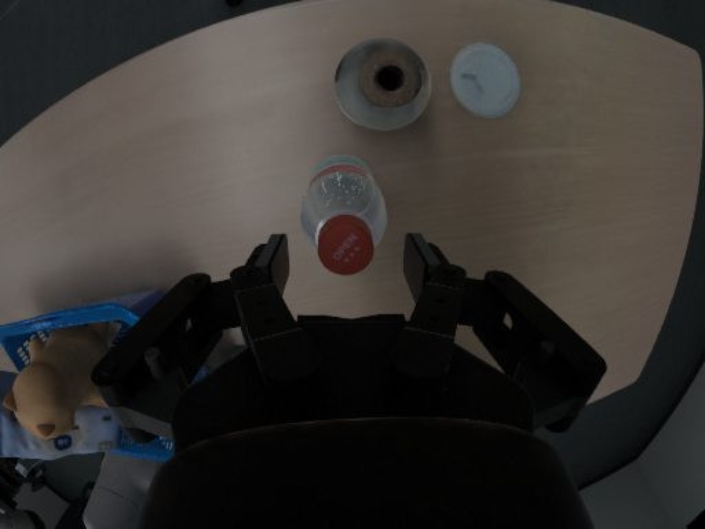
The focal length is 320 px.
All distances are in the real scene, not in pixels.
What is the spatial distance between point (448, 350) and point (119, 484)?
690 mm

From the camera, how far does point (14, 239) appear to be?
11.87 inches

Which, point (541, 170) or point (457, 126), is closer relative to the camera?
point (457, 126)

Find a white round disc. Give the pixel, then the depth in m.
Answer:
(482, 95), 0.269 m

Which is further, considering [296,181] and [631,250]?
[631,250]

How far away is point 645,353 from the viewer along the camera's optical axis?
0.474 meters

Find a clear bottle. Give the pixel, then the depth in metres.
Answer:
(329, 185), 0.186 metres

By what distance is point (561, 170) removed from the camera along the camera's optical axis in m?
0.305

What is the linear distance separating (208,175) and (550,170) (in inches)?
14.55

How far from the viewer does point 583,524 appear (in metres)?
0.021

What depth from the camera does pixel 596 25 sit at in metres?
0.222

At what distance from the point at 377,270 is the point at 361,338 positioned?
0.893ft

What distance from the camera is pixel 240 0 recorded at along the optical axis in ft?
2.338

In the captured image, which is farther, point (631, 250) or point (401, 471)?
point (631, 250)

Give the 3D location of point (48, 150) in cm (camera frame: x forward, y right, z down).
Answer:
(25.7, -38.3, -14.3)

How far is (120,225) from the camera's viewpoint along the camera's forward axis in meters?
0.311

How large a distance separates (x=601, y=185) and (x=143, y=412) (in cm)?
46.4

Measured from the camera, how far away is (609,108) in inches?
10.57

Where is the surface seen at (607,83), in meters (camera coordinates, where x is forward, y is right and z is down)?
(0.255, 0.306, -0.217)
